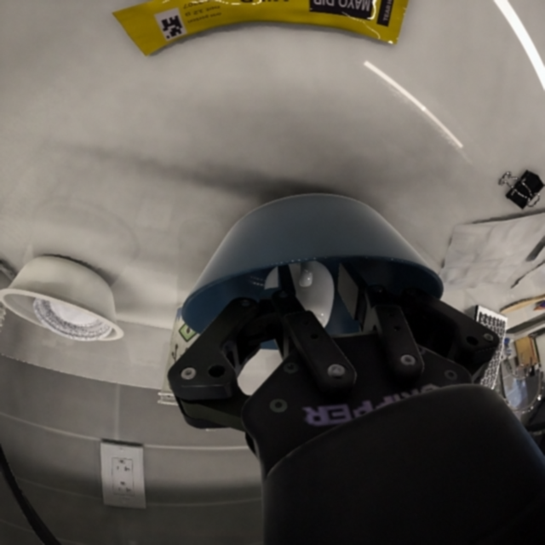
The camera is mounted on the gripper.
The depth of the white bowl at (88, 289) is 8.2 inches.
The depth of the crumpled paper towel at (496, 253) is 8.5 inches.
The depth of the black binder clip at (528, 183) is 4.9 inches.
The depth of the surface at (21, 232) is 6.5 inches.
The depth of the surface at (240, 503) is 13.4 inches.
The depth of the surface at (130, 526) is 9.5 inches.
